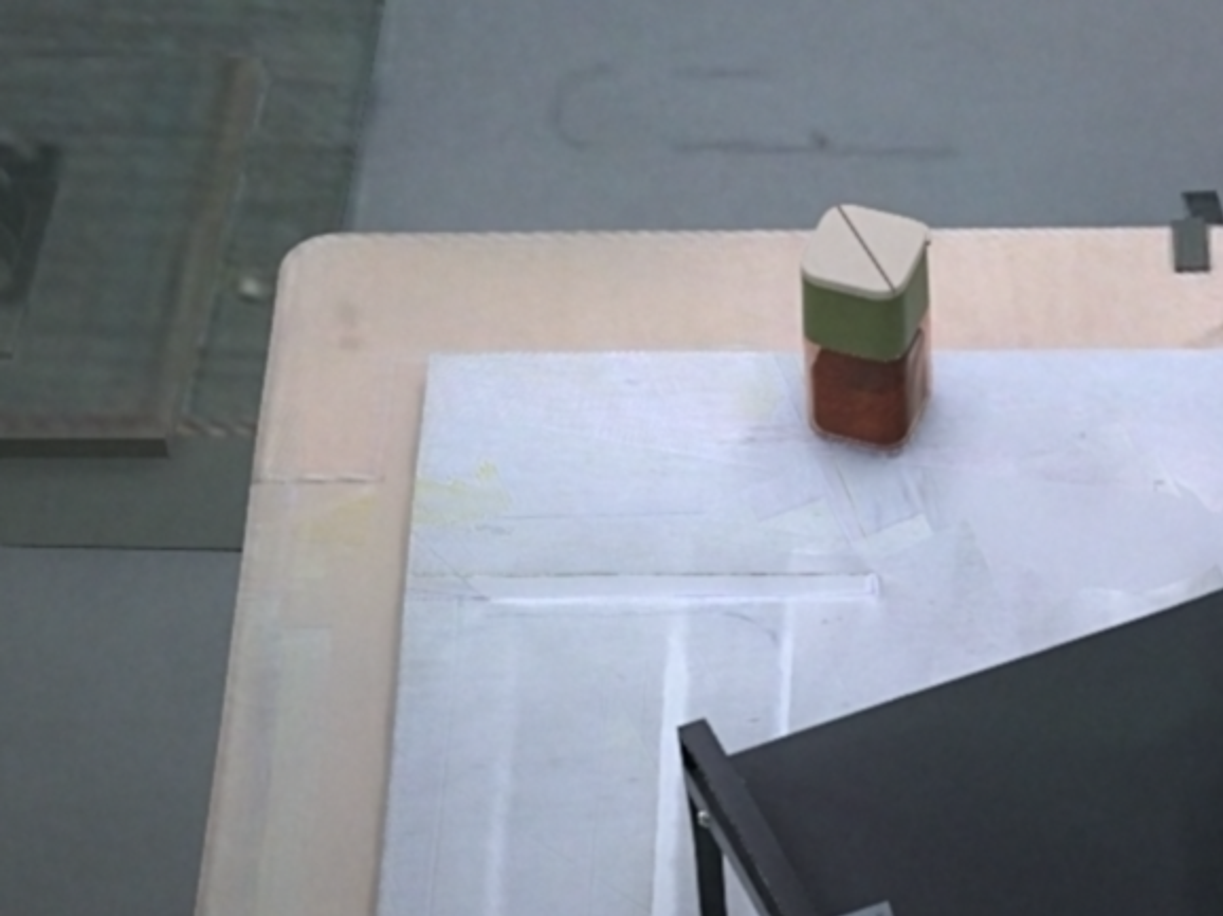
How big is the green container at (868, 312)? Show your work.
Physical span ~ 13.8 cm
Edge pixels: (864, 207), (868, 450)
Span in pixels = sqrt((868 - 864)**2 + (450 - 207)**2) = 243 px
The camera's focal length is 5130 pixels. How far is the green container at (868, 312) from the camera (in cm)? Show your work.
Depth = focal length * physical span / span in pixels = 5130 * 13.8 / 243 = 291.3 cm
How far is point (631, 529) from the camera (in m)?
2.77
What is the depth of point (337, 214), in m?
3.91
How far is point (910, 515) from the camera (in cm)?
277.2
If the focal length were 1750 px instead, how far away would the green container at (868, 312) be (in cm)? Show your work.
Depth = focal length * physical span / span in pixels = 1750 * 13.8 / 243 = 99.4 cm
